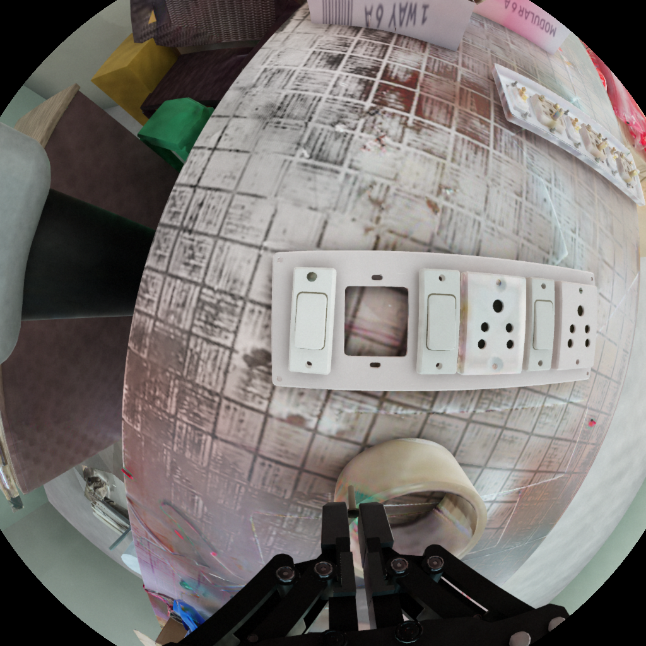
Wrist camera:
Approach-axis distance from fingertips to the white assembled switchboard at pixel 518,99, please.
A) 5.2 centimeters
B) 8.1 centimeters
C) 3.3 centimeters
B) 8.1 centimeters
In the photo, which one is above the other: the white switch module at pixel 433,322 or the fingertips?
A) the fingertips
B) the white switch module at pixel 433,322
B) the white switch module at pixel 433,322
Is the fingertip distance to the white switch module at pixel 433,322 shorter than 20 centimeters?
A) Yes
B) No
A) Yes
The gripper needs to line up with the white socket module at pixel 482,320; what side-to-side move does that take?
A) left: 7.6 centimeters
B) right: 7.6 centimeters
B) right: 7.6 centimeters
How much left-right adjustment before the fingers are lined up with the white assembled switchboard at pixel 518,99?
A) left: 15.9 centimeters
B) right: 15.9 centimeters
B) right: 15.9 centimeters
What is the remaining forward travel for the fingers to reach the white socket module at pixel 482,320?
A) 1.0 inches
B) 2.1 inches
B) 2.1 inches
